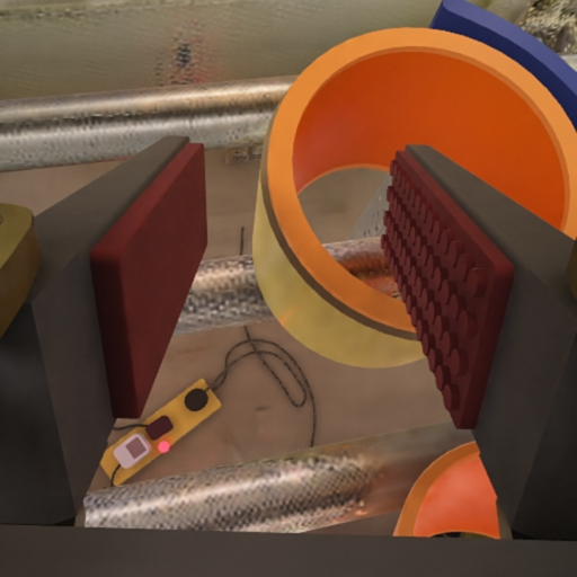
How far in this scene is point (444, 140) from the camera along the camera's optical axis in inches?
6.36

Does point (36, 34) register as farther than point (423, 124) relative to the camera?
Yes

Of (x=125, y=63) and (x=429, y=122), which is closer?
(x=429, y=122)

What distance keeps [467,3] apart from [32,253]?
0.452 feet

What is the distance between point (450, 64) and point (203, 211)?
8.0cm

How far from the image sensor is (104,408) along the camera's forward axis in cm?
5.7

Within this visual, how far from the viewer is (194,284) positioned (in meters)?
0.17

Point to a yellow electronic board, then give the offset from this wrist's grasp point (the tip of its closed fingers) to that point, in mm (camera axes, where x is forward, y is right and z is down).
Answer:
[138, 443], offset (650, -220, 243)

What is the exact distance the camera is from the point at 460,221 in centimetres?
6.4

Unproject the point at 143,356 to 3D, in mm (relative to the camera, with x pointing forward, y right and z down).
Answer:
(62, -17, 8)

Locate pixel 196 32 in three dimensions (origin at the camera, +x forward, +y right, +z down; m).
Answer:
(0.219, -0.039, -0.108)

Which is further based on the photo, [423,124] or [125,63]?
[125,63]

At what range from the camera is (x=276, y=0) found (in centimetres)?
21.1

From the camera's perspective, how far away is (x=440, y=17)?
140mm

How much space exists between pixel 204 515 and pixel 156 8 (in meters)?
0.19

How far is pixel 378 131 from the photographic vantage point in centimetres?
16.6

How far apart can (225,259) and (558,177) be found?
0.10 metres

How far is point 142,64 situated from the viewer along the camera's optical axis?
0.23 meters
